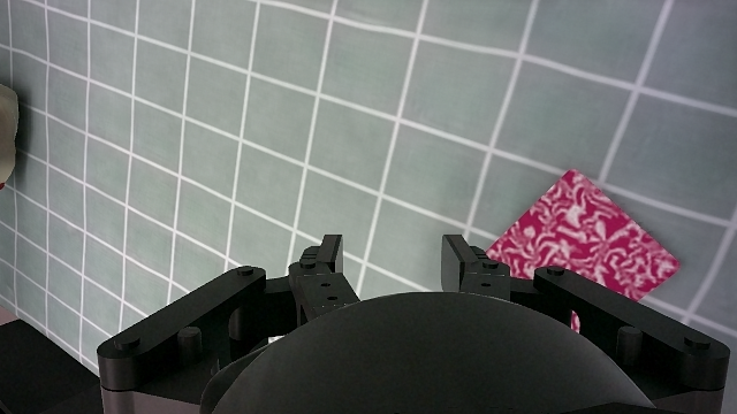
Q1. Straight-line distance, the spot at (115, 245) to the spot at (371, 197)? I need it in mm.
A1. 225 mm.

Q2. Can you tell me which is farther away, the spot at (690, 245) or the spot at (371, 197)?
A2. The spot at (371, 197).

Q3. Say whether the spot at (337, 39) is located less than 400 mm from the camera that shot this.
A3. Yes.

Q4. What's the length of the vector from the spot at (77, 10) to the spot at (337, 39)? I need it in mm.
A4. 212 mm.

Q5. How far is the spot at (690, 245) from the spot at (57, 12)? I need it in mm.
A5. 408 mm.

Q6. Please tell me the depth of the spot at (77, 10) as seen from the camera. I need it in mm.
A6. 359 mm.

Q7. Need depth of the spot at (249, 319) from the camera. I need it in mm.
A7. 155 mm.

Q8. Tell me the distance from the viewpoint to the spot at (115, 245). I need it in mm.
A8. 391 mm.

